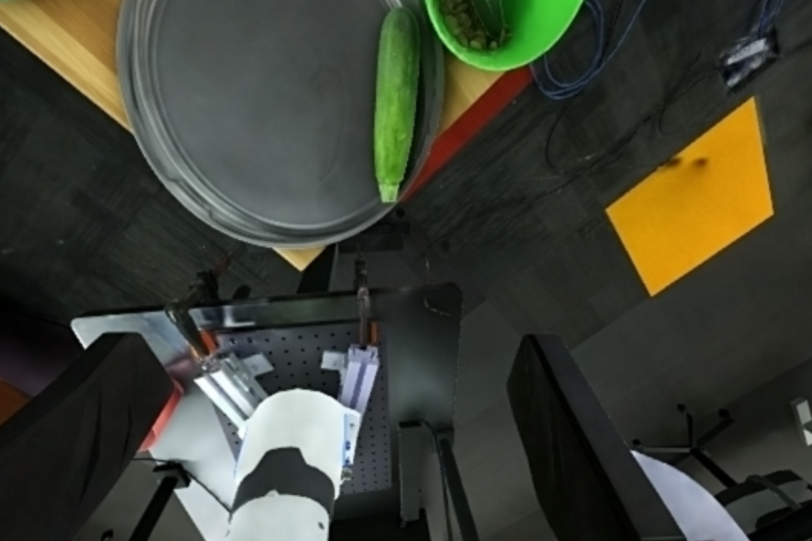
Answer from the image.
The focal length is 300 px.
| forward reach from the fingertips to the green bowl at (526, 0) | 37.5 centimeters |
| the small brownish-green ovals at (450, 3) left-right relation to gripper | right |
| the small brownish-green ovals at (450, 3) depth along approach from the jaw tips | 36.0 centimeters |
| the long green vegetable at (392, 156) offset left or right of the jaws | right by 1.4 centimeters |
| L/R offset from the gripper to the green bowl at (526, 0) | right by 15.9 centimeters |
